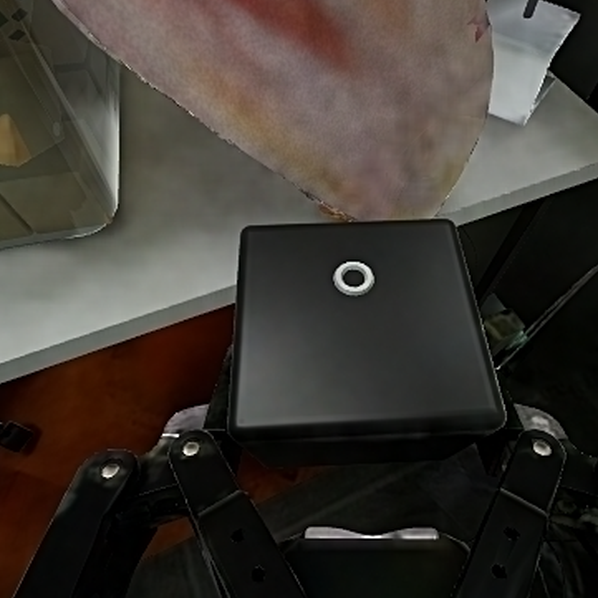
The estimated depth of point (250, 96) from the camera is 20 cm.
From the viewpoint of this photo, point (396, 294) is 13 cm away.
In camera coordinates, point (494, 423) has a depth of 11 cm.
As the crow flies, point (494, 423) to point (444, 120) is 22 cm.
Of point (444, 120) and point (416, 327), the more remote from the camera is point (444, 120).
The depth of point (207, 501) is 10 cm.
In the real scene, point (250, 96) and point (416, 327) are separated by 14 cm, point to point.
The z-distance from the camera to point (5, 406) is 100 cm.
